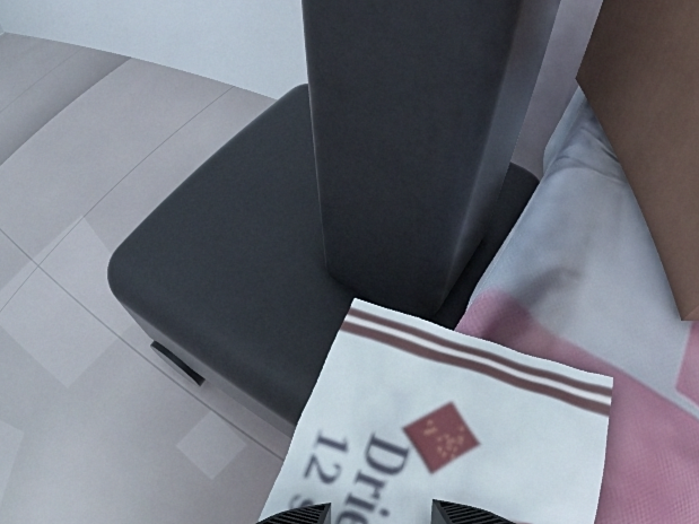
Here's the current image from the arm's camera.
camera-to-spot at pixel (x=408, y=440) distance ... 16.3 cm
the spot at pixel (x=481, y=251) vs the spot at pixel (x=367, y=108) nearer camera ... the spot at pixel (x=367, y=108)
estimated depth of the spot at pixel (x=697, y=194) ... 18.7 cm
